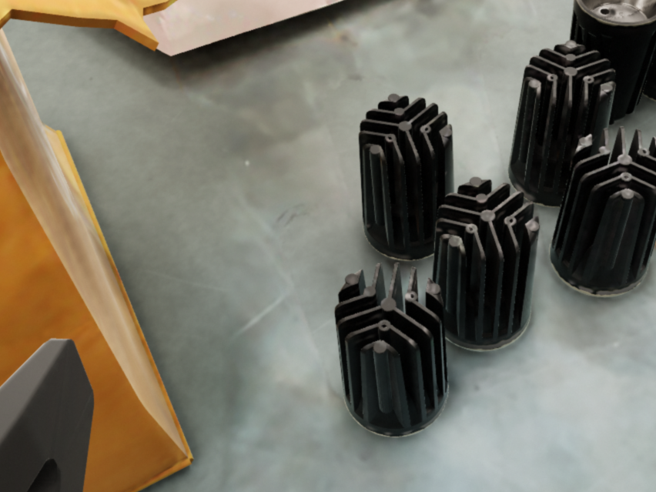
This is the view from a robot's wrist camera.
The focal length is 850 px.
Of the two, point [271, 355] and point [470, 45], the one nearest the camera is point [271, 355].
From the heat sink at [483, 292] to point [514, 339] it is five centimetres.
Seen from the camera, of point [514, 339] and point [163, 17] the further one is point [163, 17].
